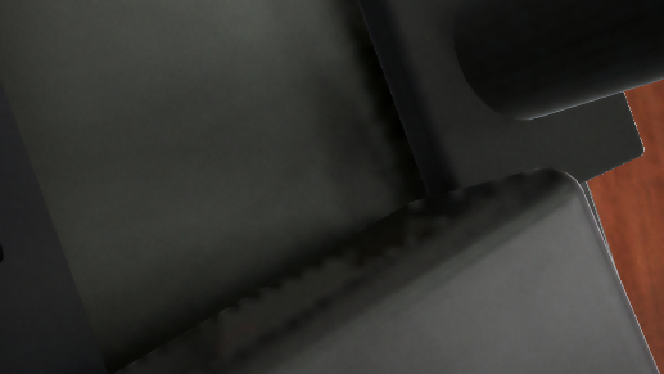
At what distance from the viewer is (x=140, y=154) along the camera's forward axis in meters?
0.196

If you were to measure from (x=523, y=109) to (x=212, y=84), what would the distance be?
0.226ft

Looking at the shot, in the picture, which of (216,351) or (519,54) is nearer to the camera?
(216,351)

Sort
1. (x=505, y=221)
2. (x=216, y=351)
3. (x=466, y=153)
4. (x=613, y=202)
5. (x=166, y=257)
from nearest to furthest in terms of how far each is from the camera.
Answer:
(x=216, y=351), (x=505, y=221), (x=166, y=257), (x=466, y=153), (x=613, y=202)

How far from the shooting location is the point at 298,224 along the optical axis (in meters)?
0.212

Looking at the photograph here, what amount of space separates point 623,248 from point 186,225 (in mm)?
1262

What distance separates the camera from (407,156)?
228 millimetres

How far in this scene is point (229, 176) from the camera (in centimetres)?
20.5

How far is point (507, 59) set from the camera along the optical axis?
0.682 feet

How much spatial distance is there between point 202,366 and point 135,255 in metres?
0.057

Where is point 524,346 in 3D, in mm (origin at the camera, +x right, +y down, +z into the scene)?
(32, 27, 166)

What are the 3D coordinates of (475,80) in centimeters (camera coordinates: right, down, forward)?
(3.2, -2.4, 21.9)

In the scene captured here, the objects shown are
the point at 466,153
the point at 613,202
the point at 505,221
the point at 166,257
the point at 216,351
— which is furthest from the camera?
the point at 613,202

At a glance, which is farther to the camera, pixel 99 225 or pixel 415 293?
pixel 99 225

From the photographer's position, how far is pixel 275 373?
137 millimetres

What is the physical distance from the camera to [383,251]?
0.557 feet

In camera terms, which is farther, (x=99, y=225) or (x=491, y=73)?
(x=491, y=73)

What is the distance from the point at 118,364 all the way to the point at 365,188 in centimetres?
6.8

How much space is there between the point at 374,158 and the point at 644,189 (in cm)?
127.2

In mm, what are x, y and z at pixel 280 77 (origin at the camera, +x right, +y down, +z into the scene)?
(-11, -24, 215)

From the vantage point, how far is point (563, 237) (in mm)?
178

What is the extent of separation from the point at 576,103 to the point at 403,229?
0.182 feet

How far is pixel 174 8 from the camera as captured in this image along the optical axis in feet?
0.671
